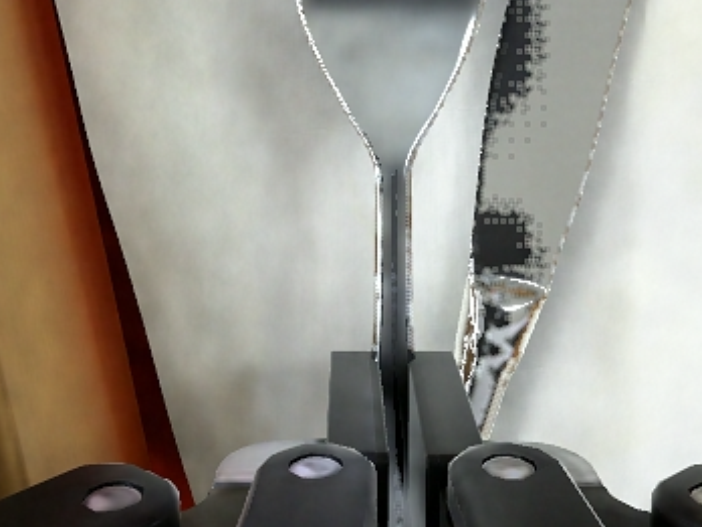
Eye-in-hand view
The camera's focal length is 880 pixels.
Operator: The point at x=273, y=366 is how far from the camera? A rough figure will do.
Robot: Roughly 16 centimetres from the viewpoint.
Operator: camera to the point at x=317, y=162 distance pls
A rough figure will do.
Robot: Roughly 15 centimetres from the viewpoint.
Operator: How far do you reckon the point at x=273, y=366 is from the point at x=684, y=29? A rough figure will do.
Robot: 9 centimetres
Operator: In this photo, does the point at x=684, y=29 lie less than 26 centimetres from the point the shot was taken from? Write 1 for yes and 0 for no.
Robot: 1
Operator: Tell me the distance from the viewpoint to the point at x=343, y=263. A rough figure will do.
Robot: The depth is 16 centimetres.
Operator: What distance is the point at x=65, y=227 from the camera at? A rough figure will do.
Robot: Around 14 centimetres.
Operator: Depth of the point at x=273, y=170 from the viewer? A rough figure will do.
Robot: Looks like 15 centimetres.
Operator: How far does the point at x=136, y=235 lie from the point of view of this shot? A rough figure will do.
Robot: I'd estimate 15 centimetres.
